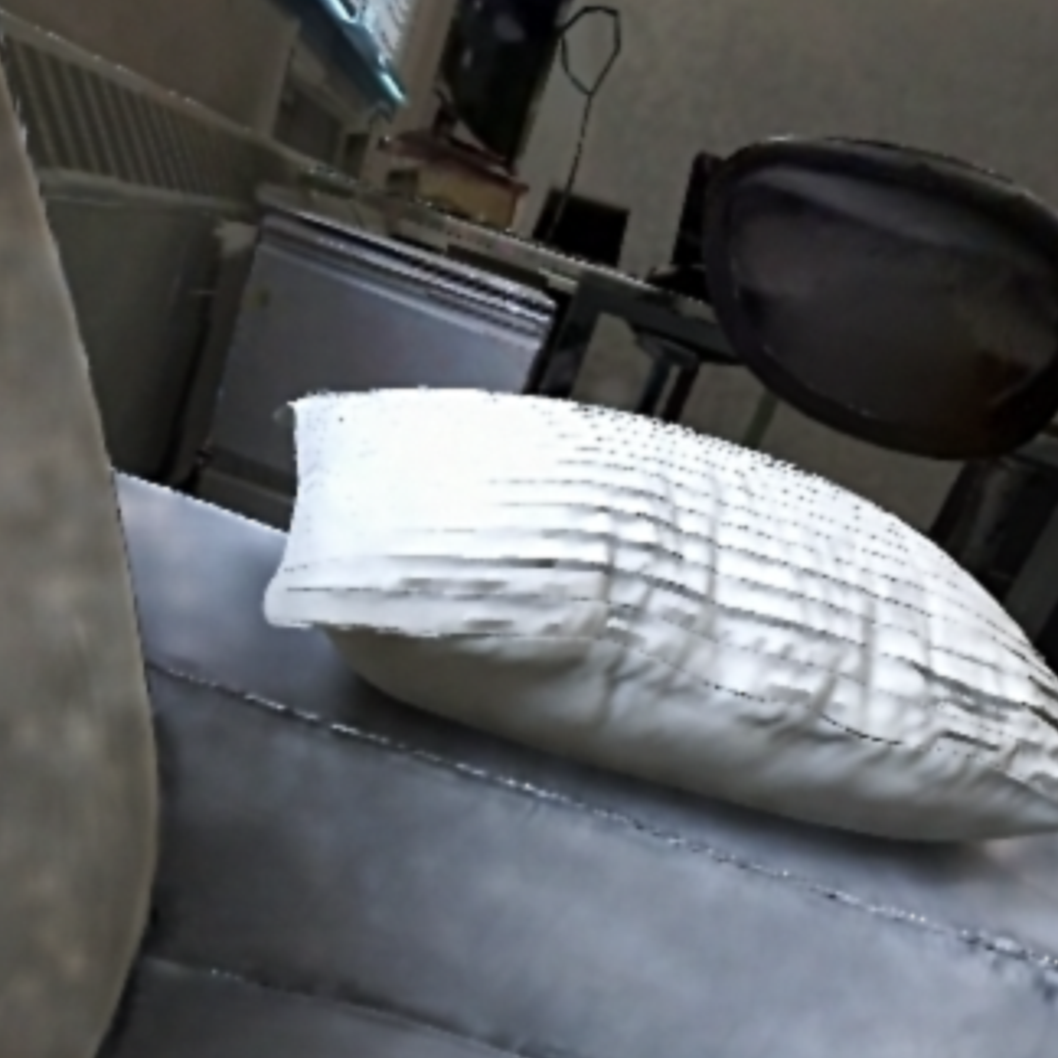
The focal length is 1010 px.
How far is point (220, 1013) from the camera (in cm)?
42.2
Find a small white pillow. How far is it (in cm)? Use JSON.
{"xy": [755, 622], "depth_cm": 43.0}
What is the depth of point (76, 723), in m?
0.300
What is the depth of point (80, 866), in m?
0.302
